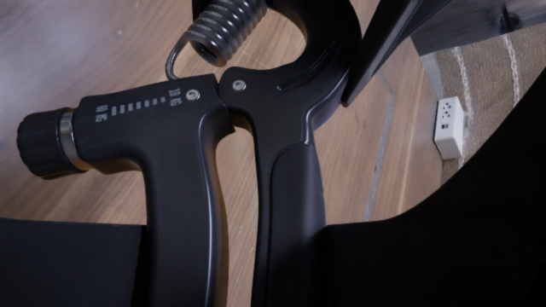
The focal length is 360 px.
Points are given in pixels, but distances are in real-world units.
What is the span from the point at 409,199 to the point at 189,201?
0.650 metres

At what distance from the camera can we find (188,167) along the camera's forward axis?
0.097m

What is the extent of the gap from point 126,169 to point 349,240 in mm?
76

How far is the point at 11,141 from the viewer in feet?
0.713

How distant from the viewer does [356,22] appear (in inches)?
4.52

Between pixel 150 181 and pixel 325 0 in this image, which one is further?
pixel 325 0

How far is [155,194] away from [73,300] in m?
0.034

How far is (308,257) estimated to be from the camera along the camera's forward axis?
0.086 m

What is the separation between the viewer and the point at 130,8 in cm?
29.1

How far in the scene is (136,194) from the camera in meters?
0.272

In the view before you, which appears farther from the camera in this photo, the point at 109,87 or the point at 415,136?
the point at 415,136

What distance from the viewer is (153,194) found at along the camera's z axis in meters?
0.095

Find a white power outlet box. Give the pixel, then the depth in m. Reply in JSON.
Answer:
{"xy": [448, 144], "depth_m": 0.821}

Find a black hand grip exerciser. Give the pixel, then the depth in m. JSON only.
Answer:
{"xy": [180, 143], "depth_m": 0.100}

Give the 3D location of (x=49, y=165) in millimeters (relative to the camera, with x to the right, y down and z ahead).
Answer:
(-66, 4, 107)

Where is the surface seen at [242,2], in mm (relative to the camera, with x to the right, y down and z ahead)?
(-10, -50, 121)

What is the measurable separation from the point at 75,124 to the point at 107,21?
204 millimetres

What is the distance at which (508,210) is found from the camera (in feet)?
0.087

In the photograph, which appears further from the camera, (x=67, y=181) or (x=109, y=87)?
(x=109, y=87)
